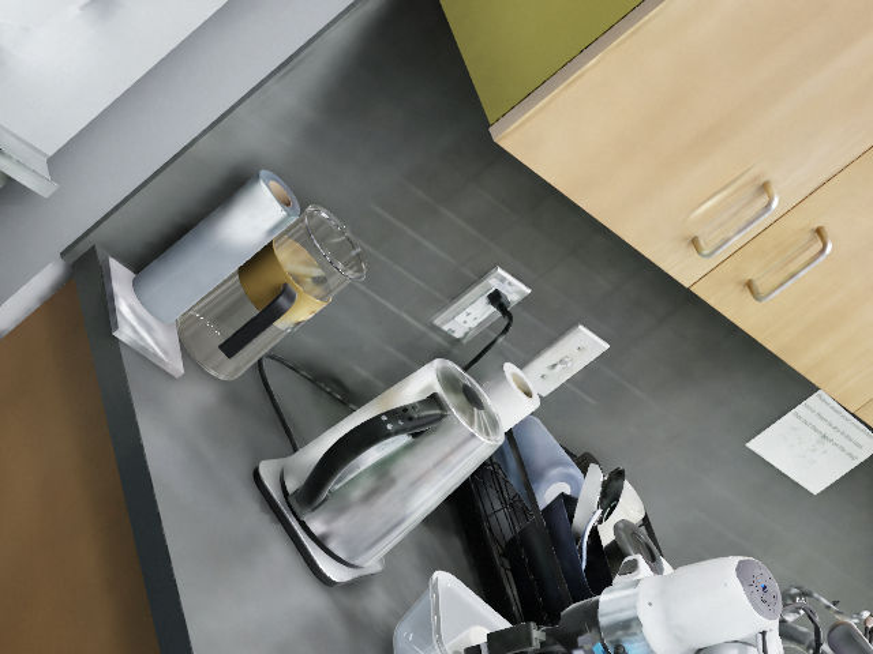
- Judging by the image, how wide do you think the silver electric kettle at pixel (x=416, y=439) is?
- Approx. 0.14 meters.
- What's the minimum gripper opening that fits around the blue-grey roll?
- Approx. 0.07 meters.
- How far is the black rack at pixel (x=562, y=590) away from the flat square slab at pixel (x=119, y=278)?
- Approx. 0.65 meters.
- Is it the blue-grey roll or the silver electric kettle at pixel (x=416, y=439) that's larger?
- The silver electric kettle.
